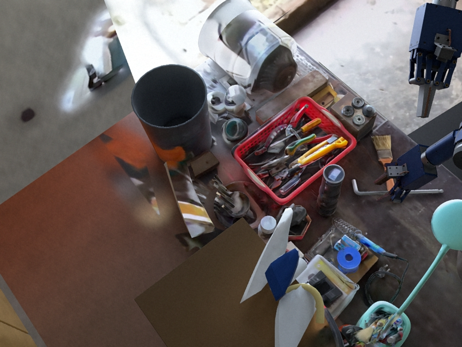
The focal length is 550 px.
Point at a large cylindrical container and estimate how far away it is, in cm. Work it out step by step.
Location: (229, 43)
Edge pixels: (209, 13), (290, 82)
Apparent span = sqrt((290 - 209)^2 + (82 - 13)^2) = 106 px
Real span ≈ 30.3 cm
Depth = focal length * real span / apparent span = 550 * 30.3 / 106 = 157.2 cm
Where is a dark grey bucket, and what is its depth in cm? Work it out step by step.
Location: (182, 137)
Edge pixels: (153, 68), (201, 155)
Apparent span = sqrt((201 - 153)^2 + (155 - 68)^2) = 99 px
Real span ≈ 27.0 cm
Depth = focal length * real span / apparent span = 550 * 27.0 / 99 = 150.0 cm
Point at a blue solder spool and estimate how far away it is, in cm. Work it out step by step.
Location: (351, 256)
Edge pixels: (348, 246), (348, 274)
Apparent span = 274 - 246 = 28 px
Real span ≈ 7.0 cm
Depth = focal length * real span / apparent span = 550 * 7.0 / 28 = 137.5 cm
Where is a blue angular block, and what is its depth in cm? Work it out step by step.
Location: (286, 271)
Edge pixels: (271, 291), (291, 250)
Apparent span = sqrt((291 - 271)^2 + (291 - 250)^2) = 46 px
Real span ≈ 8.8 cm
Depth = focal length * real span / apparent span = 550 * 8.8 / 46 = 105.2 cm
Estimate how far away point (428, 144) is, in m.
1.96
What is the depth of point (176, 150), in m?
1.45
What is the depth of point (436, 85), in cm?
97.2
